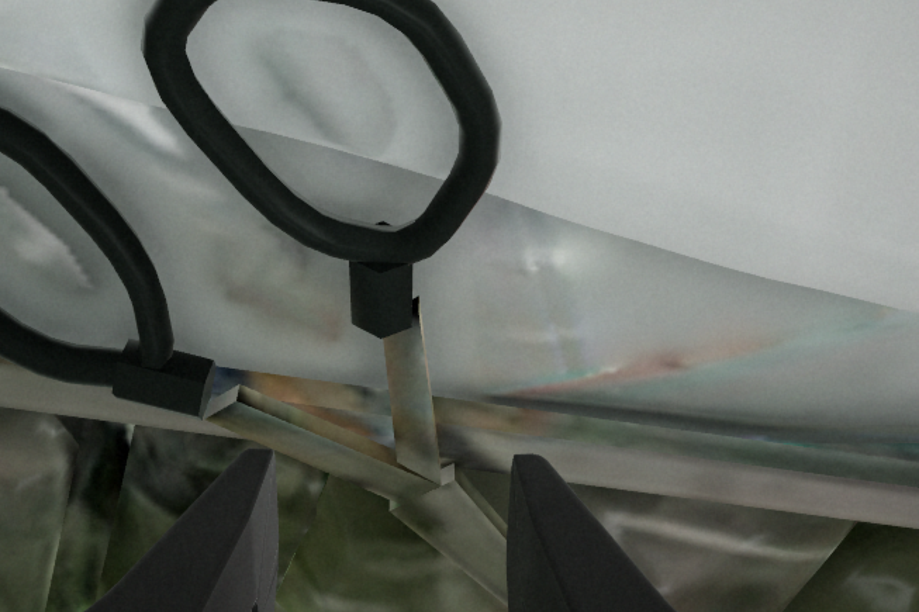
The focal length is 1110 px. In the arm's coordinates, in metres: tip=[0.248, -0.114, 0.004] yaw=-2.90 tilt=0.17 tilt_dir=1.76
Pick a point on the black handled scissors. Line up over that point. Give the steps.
Black handled scissors: at (413, 487)
Going straight down, the gripper lands at: (398, 302)
Gap right in the picture ≈ 0.002 m
Gap up in the picture ≈ -0.037 m
Picture right, in the arm's axes = (cos(yaw), sin(yaw)) = (cos(-2.90), sin(-2.90)) = (-0.971, -0.239)
Picture up, in the arm's axes = (-sin(yaw), cos(yaw)) = (0.239, -0.971)
Move = gap right × picture right + gap up × picture up = 0.002 × (-0.971, -0.239) + (-0.037) × (0.239, -0.971) = (-0.011, 0.035) m
Target = tip + move = (0.248, -0.114) + (-0.011, 0.035) = (0.237, -0.079) m
Length of the move = √((-0.011)² + 0.035²) = 0.037 m
Lined up already (within 0.02 m)? 0.037 ≥ 0.02, so no
